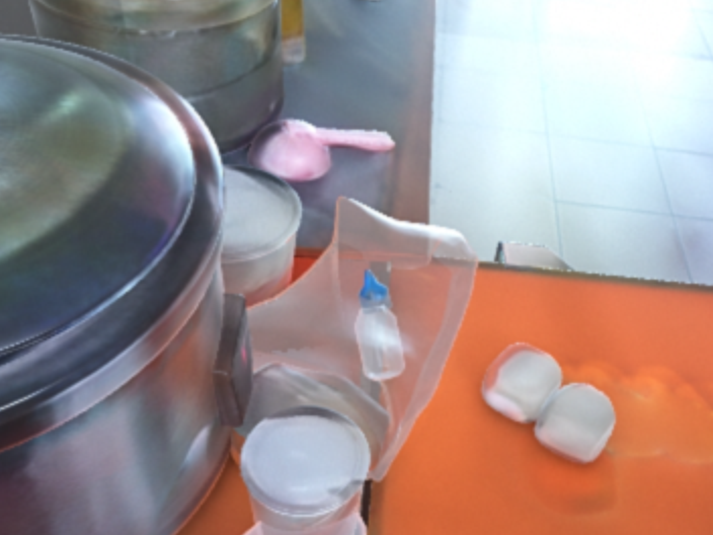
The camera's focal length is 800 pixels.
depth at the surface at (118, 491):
0.693 metres
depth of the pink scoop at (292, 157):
1.195 metres
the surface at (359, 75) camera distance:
1.449 metres
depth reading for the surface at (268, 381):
0.869 metres
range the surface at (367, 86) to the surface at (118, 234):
0.877 metres
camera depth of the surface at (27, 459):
0.604 metres
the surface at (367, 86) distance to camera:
1.426 metres
